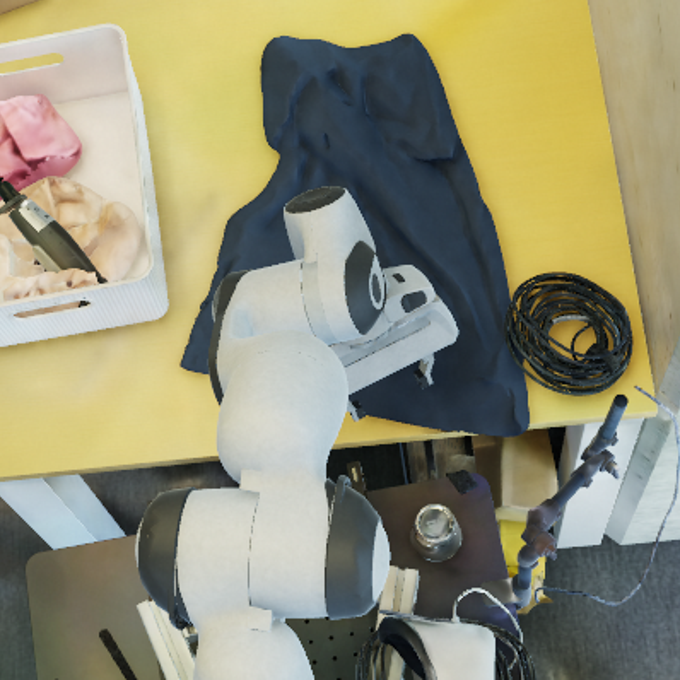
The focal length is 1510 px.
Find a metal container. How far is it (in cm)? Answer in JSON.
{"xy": [431, 532], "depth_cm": 182.7}
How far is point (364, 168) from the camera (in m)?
2.045
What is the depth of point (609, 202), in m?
2.027
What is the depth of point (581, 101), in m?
2.086
